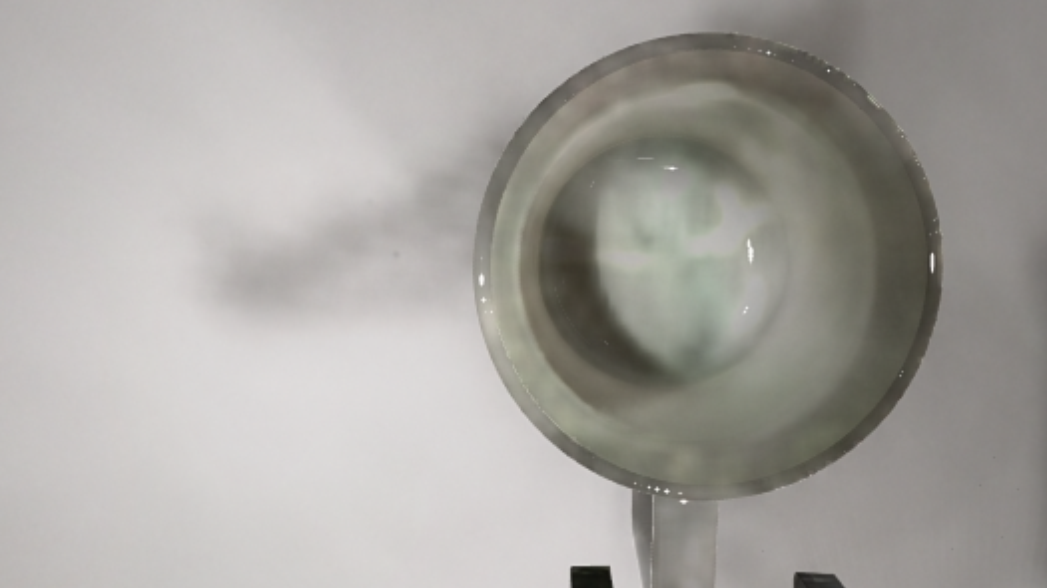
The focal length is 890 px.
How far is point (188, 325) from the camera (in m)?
0.266
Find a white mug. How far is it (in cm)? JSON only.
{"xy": [637, 206], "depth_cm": 25.6}
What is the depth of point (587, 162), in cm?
24.6
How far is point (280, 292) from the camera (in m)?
0.266
